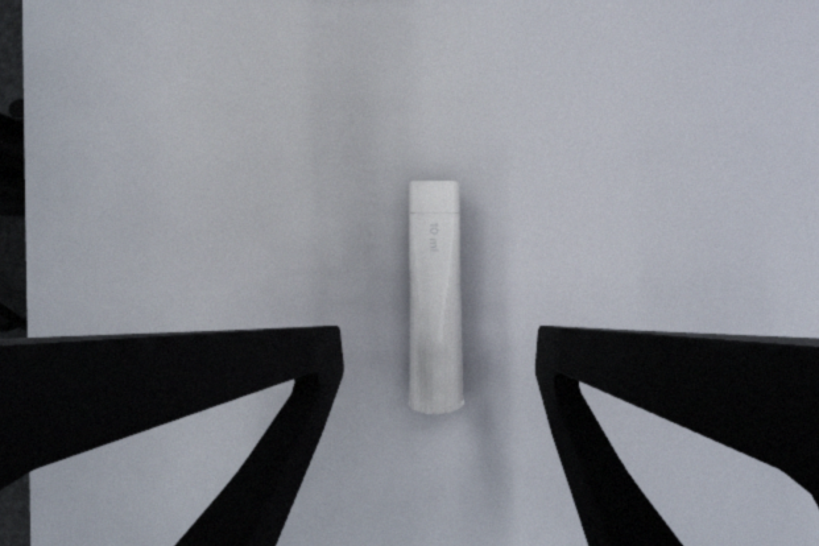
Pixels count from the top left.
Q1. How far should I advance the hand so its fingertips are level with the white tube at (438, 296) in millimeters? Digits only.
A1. 31

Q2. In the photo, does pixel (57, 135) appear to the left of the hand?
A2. Yes.

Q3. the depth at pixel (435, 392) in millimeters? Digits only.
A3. 109

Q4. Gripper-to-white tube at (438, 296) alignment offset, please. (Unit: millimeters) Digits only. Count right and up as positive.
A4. -2, 6

